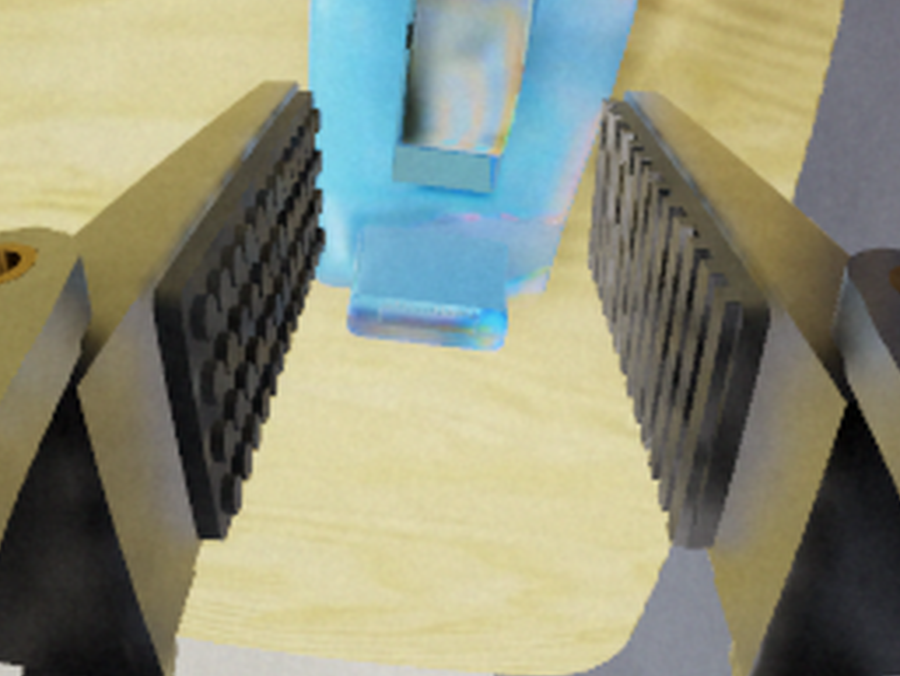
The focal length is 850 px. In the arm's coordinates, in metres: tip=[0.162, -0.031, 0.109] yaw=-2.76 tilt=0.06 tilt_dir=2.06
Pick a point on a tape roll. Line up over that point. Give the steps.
Tape roll: at (453, 5)
Going straight down, the gripper lands at: (458, 96)
Error right in the picture ≈ -0.002 m
Error up in the picture ≈ 0.014 m
Picture right, in the arm's axes = (cos(yaw), sin(yaw)) = (cos(-2.76), sin(-2.76)) = (-0.928, -0.372)
Picture up, in the arm's axes = (-sin(yaw), cos(yaw)) = (0.372, -0.928)
Move = error right × picture right + error up × picture up = -0.002 × (-0.928, -0.372) + 0.014 × (0.372, -0.928) = (0.007, -0.012) m
Goal = tip + move = (0.162, -0.031) + (0.007, -0.012) = (0.169, -0.043) m
Length of the move = √(0.007² + (-0.012)²) = 0.014 m
Lined up already (within 0.02 m)? 0.014 < 0.02, so yes
